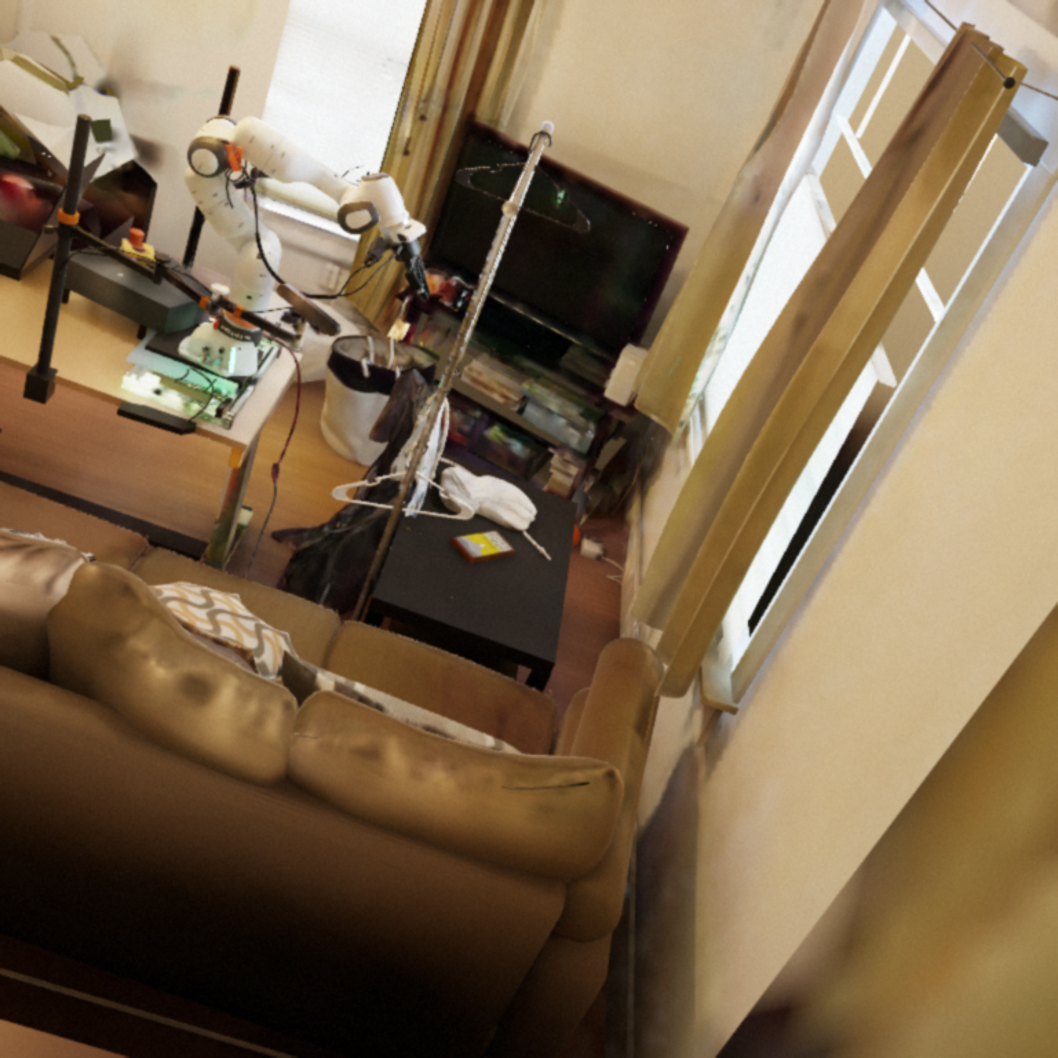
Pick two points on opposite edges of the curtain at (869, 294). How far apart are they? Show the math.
True span ≈ 164.4 cm
Opposite edges: (670, 696), (994, 43)
Span in the image = √((994 - 670)² + (696 - 43)²) = 729 px
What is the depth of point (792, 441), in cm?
279.4
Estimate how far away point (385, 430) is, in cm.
406.3
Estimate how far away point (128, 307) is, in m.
3.576
